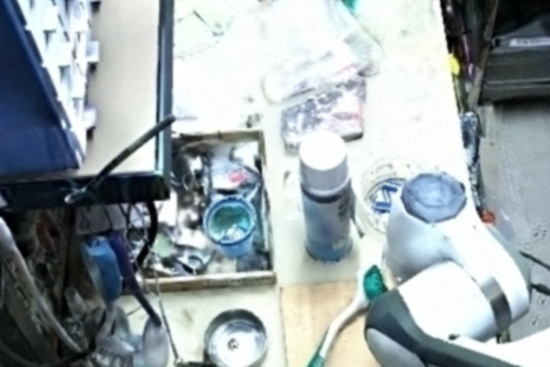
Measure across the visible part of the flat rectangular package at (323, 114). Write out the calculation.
True size ≈ 13.4 cm
Edge pixels: (281, 123), (364, 106)
Size in pixels = sqrt((364 - 281)^2 + (123 - 106)^2) = 85 px
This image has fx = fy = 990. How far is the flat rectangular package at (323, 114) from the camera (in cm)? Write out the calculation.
Distance = focal length * true size / size in pixels = 990 * 13.4 / 85 = 156.1 cm
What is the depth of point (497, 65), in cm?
250.2
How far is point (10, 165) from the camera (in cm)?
86.0
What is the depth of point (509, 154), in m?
2.583
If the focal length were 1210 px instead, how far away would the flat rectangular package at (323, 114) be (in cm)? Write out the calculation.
Distance = focal length * true size / size in pixels = 1210 * 13.4 / 85 = 190.8 cm
